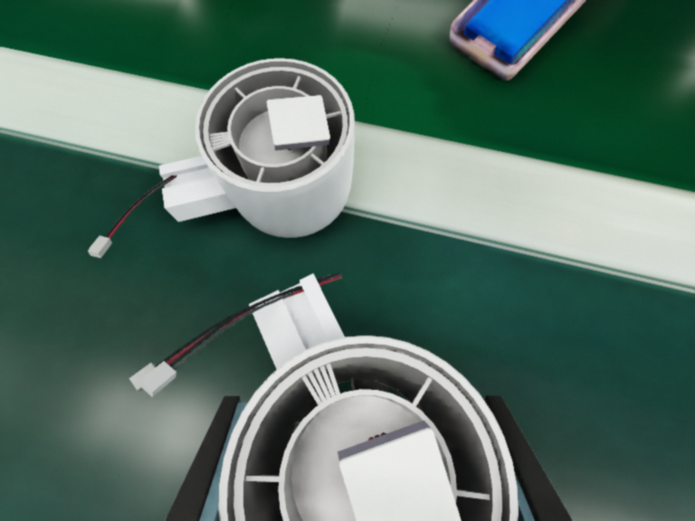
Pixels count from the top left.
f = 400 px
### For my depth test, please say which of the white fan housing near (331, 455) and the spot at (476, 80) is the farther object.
the spot at (476, 80)

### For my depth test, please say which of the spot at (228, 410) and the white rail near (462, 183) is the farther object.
the white rail near (462, 183)

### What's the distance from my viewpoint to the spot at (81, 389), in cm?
17.3cm

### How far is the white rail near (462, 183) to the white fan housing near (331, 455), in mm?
153mm

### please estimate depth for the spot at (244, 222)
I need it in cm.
19.9cm

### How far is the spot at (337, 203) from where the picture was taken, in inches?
7.0in

